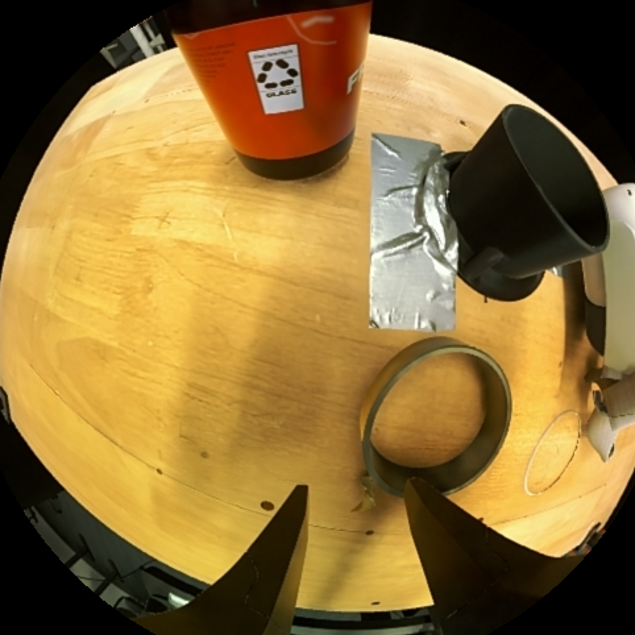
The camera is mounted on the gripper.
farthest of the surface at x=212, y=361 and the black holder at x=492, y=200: the surface at x=212, y=361
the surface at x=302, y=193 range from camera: 4.8 in
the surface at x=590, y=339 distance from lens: 3.7 in
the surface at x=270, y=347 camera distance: 4.7 in
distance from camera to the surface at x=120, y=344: 4.8 in
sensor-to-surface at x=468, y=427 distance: 4.4 in
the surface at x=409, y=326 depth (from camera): 4.6 in
